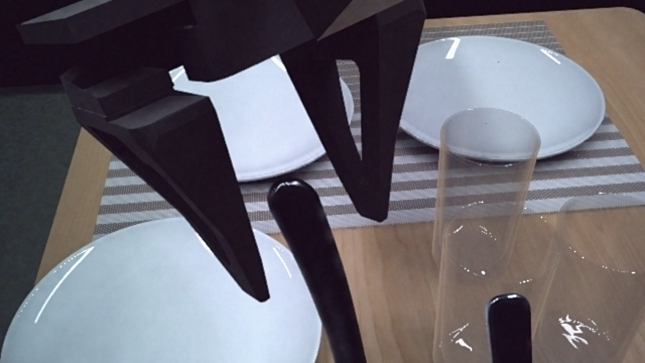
What's the camera depth reading for point (561, 165)?
Options: 6.4 centimetres | 13.3 centimetres | 27.8 centimetres | 58.0 centimetres

58.0 centimetres

What's the camera depth reading for point (90, 223)?
Options: 54.5 centimetres | 104.8 centimetres

54.5 centimetres

What's the camera depth reading for point (422, 57)?
Options: 69.3 centimetres | 121.4 centimetres

69.3 centimetres

What's the camera depth reading for point (421, 9)?
Options: 10.1 centimetres | 20.2 centimetres

20.2 centimetres

